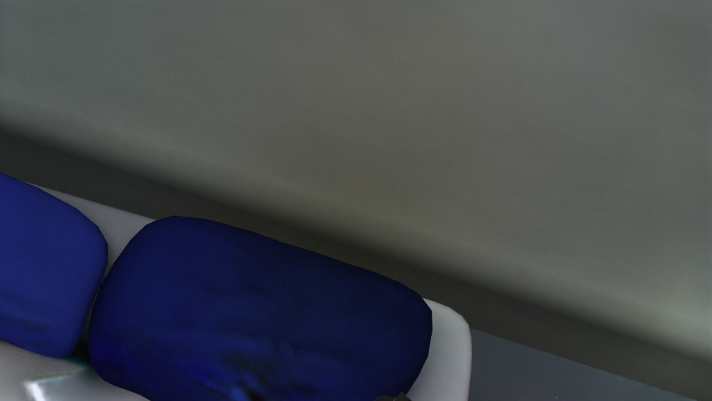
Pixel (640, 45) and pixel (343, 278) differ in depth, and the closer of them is pixel (343, 278).
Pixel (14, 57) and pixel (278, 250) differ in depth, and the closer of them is pixel (278, 250).
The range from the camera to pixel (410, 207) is 2.8m.
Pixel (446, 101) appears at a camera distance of 2.6m.
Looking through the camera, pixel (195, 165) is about 2.8m away.
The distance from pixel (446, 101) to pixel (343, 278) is 0.7m.
